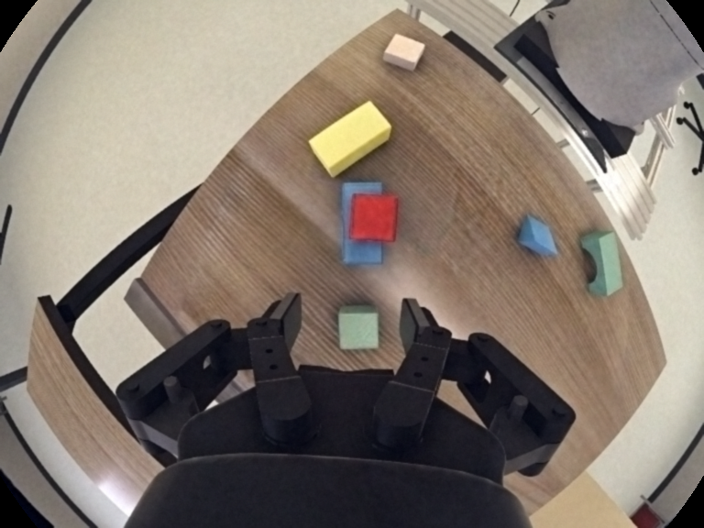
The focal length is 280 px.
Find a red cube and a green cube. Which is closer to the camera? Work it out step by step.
Red cube: at (379, 218), depth: about 17.3 cm
Green cube: at (356, 330), depth: about 21.1 cm
Depths: 17.3 < 21.1
Answer: red cube
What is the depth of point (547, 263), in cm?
23.0
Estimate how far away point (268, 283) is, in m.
0.241
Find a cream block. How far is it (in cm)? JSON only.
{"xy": [401, 52], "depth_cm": 20.6}
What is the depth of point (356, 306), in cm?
23.4
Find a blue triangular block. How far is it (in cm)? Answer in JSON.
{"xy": [541, 232], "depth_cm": 21.3}
